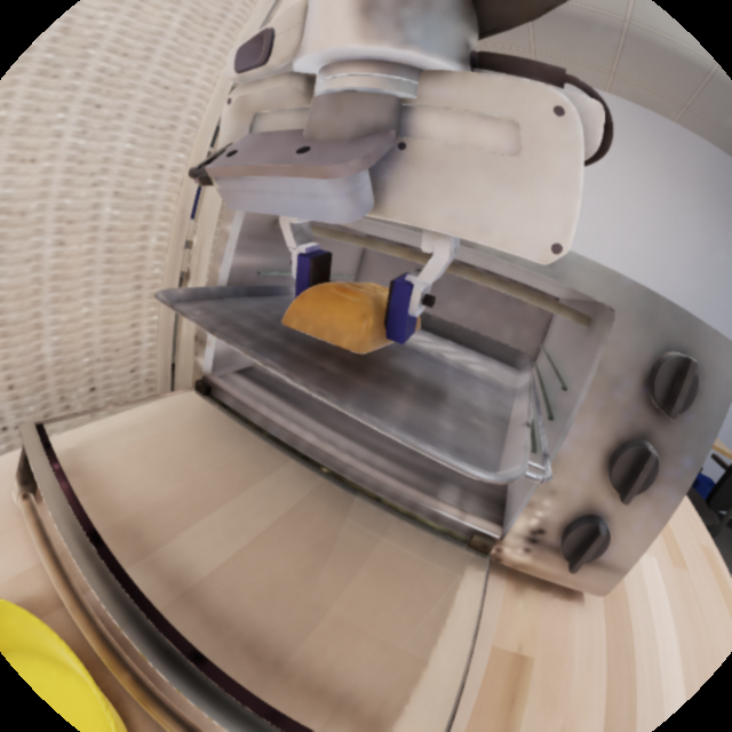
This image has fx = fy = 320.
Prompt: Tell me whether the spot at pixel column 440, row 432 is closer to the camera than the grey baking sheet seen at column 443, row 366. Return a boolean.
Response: True

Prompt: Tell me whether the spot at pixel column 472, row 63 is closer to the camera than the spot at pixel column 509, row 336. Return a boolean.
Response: True

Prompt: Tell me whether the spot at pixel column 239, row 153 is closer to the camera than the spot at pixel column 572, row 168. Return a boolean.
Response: False

